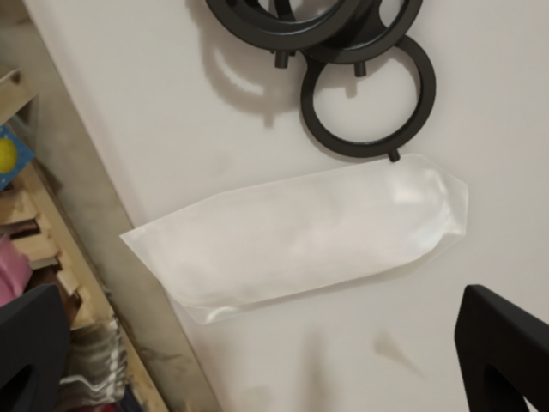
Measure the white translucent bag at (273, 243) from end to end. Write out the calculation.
Actual span ≈ 15.3 cm
Edges: (151, 272), (468, 199)
Span in pixels = sqrt((468 - 151)^2 + (272 - 199)^2) = 325 px
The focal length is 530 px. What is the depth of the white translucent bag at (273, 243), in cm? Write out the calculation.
Depth = focal length * actual span / span in pixels = 530 * 15.3 / 325 = 25.0 cm
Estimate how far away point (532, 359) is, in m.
0.076
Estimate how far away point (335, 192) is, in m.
0.235
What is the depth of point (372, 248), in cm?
24.0
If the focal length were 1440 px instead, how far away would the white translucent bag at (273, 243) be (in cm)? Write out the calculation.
Depth = focal length * actual span / span in pixels = 1440 * 15.3 / 325 = 67.8 cm
